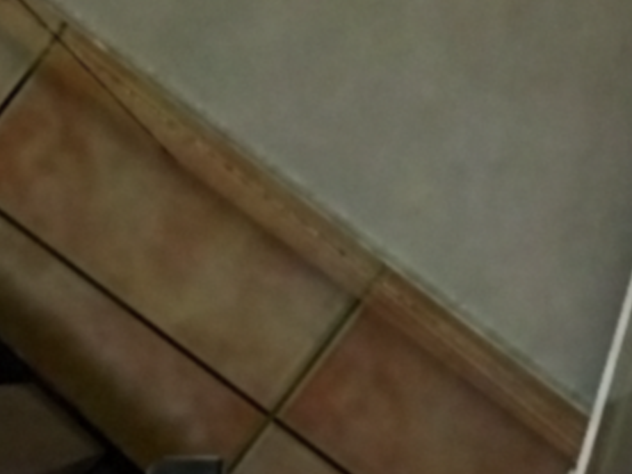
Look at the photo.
**Question:** Any idea how far point <585, 336> is from point <71, 158>?
A: 1.71 meters
B: 1.00 meters
**Answer:** B

**Question:** Who's closer to the camera, point <83, 390> or point <398, 235>?
A: point <398, 235>
B: point <83, 390>
**Answer:** A

**Question:** I'd like the distance from the camera to point <71, 158>.
A: 1.47 meters
B: 0.71 meters
**Answer:** A

